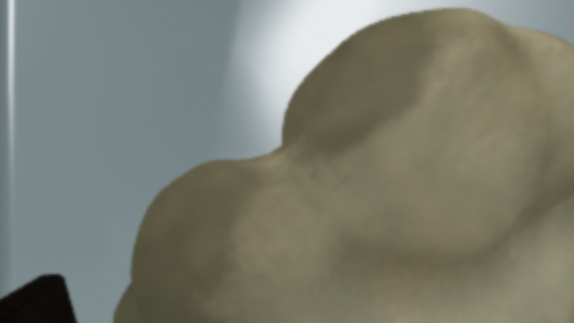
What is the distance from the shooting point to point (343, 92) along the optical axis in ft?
0.271

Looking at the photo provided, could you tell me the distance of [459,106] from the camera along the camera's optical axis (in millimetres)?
83

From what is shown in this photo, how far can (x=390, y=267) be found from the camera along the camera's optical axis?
85 mm

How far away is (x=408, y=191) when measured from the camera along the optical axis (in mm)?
82

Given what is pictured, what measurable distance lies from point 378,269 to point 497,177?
17mm

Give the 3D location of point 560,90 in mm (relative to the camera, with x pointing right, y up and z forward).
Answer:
(33, 8, 88)

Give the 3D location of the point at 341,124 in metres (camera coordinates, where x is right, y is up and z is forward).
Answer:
(0.006, 0.004, 0.081)

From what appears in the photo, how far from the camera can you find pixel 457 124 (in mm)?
82

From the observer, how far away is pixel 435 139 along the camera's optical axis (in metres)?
0.081

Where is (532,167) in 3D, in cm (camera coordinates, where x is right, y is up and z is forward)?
(2.8, -0.1, 8.4)

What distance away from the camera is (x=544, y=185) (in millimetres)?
88

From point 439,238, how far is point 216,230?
0.024 m

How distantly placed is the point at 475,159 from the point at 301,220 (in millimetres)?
20

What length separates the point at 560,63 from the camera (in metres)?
0.091

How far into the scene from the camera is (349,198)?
8.3 cm

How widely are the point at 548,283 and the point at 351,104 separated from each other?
0.037 meters
